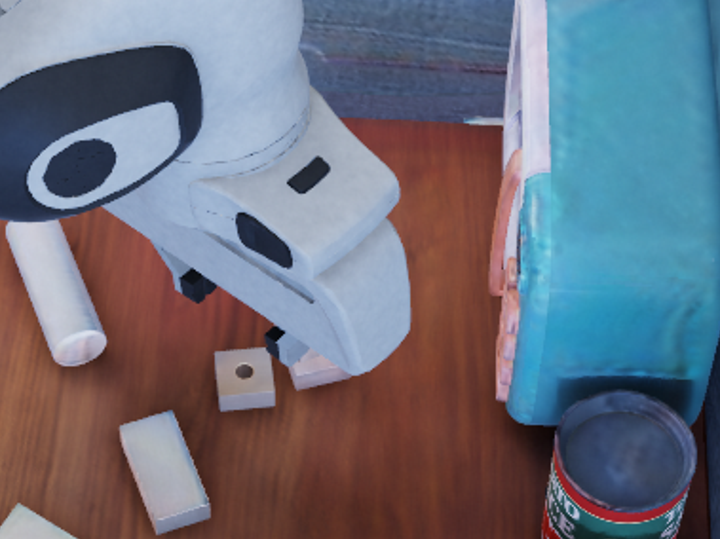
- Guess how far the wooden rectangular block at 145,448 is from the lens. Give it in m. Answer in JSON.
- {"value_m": 1.186}
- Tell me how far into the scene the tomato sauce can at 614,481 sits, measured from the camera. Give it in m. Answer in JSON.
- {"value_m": 1.118}
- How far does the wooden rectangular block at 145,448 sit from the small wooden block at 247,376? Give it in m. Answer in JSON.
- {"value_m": 0.074}
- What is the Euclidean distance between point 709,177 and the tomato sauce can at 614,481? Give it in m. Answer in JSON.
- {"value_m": 0.154}
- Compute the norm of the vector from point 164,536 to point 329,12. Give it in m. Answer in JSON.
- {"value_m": 0.439}
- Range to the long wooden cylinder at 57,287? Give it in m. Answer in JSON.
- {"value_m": 1.227}
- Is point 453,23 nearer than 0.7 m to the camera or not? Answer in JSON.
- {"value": false}
